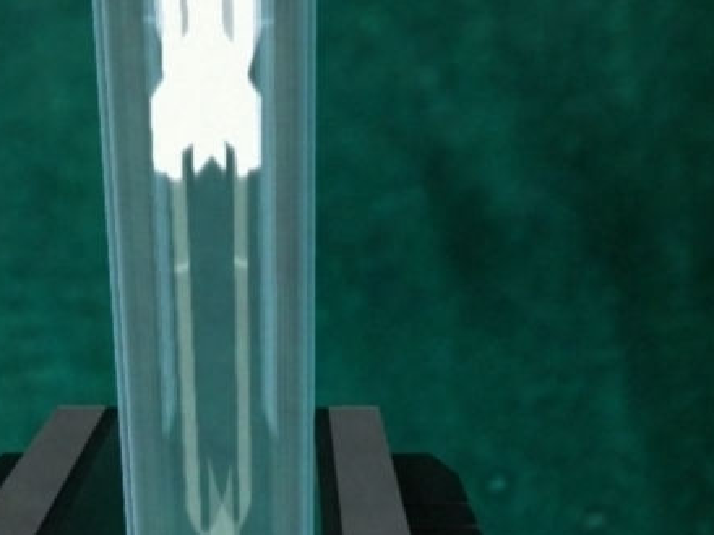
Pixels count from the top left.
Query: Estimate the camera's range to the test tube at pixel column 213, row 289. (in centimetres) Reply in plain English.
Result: I'd say 7.8 cm.
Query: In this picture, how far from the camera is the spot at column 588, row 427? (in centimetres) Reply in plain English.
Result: That's 18.7 cm.
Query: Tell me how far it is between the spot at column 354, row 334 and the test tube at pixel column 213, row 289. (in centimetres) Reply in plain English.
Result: I get 10.3 cm.
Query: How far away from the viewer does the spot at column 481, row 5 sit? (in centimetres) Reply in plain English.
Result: Close to 16.7 cm.
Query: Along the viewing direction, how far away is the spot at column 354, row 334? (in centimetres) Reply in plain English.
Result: It's roughly 18.0 cm from the lens.
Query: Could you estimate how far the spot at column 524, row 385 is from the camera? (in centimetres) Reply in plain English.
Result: It's roughly 18.4 cm from the lens.
